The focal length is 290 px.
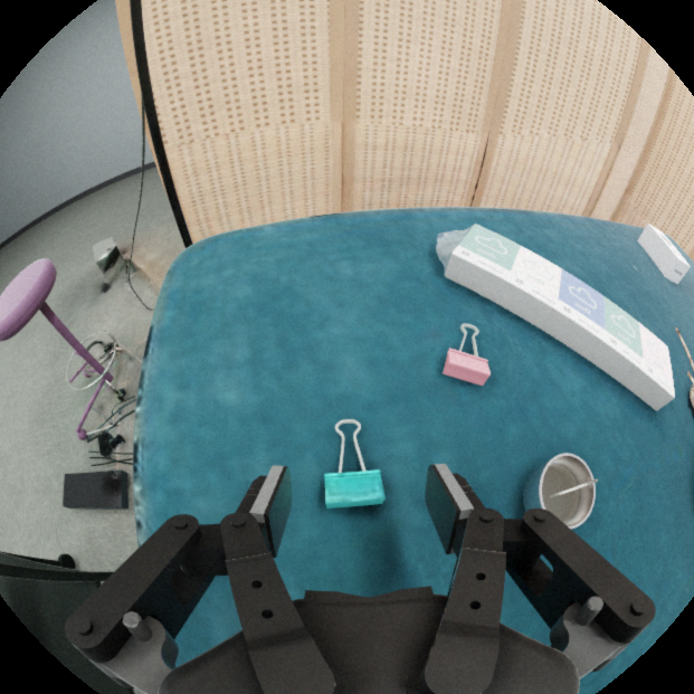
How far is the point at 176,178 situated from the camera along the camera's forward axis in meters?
0.56

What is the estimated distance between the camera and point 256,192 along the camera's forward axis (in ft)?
2.26

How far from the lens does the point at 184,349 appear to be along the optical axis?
0.700ft

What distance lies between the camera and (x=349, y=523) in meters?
0.15

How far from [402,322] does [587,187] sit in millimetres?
1092

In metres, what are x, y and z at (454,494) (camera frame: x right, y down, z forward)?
(0.039, 0.054, 0.093)

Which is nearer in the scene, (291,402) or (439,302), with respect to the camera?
(291,402)

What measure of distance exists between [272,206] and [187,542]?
2.712 feet

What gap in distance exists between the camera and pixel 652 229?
356mm

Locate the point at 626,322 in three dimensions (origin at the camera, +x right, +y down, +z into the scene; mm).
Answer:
(290, -25, 207)

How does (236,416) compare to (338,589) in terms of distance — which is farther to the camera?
(236,416)

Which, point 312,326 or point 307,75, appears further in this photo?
point 307,75

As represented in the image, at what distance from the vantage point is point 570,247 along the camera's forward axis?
1.089ft

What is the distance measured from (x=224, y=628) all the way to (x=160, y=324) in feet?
0.79

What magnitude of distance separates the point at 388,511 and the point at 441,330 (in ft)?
0.47

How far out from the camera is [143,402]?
0.602 feet

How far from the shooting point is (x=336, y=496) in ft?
0.47
